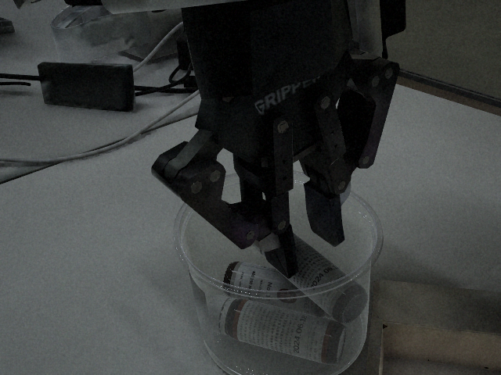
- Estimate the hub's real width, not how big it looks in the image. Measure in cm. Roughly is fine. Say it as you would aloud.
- Five centimetres.
